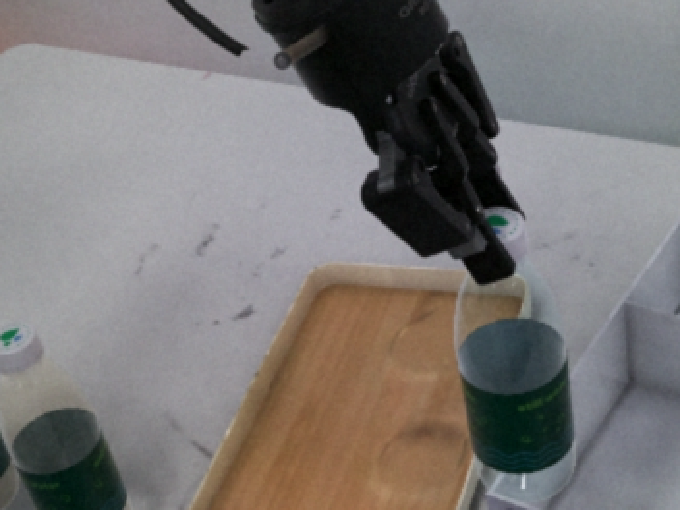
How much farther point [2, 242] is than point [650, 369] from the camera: 0.311m.
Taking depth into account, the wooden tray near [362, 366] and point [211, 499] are 0.161m apart.
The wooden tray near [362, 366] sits 1.097m from the camera.
